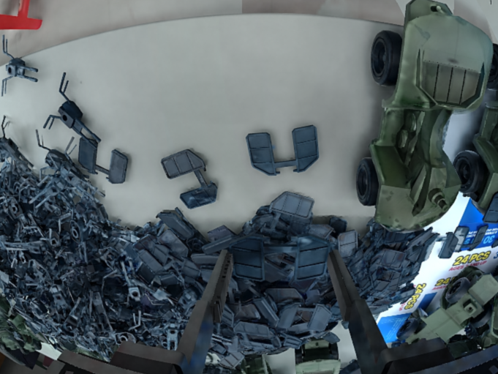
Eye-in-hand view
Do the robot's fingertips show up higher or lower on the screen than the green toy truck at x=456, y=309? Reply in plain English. The robot's fingertips are higher in the image.
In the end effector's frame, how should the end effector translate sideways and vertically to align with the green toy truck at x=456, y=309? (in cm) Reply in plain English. Aligning the claw with the green toy truck at x=456, y=309 in the tool frame takes 27.8 centimetres to the right and 18.7 centimetres down.
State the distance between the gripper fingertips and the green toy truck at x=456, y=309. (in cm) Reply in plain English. The Euclidean distance from the gripper fingertips to the green toy truck at x=456, y=309 is 35.1 centimetres.
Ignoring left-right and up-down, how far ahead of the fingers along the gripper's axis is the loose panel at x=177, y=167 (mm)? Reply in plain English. Depth-wise, along the approach, the loose panel at x=177, y=167 lies in front of the fingers by 98 millimetres.
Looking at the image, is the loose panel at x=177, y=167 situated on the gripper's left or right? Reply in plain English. Aligning the TCP with the loose panel at x=177, y=167 requires a shift to the left.
